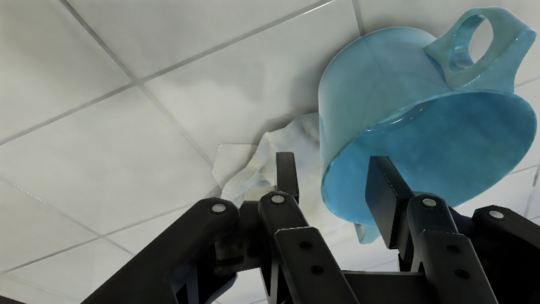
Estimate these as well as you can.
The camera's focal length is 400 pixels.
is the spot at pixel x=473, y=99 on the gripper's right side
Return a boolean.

true

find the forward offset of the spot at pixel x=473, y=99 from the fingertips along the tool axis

roughly 4.2 cm

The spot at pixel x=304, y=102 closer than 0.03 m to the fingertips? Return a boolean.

false

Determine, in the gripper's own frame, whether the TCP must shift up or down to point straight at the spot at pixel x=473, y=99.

up

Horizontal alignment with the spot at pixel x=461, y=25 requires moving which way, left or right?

right

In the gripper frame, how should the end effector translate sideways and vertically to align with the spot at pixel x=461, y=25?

right by 4.9 cm, up by 6.1 cm

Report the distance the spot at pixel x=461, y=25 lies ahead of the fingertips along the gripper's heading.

roughly 0.7 cm

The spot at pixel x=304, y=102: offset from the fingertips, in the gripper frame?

left by 0.5 cm, up by 1.3 cm, forward by 6.5 cm

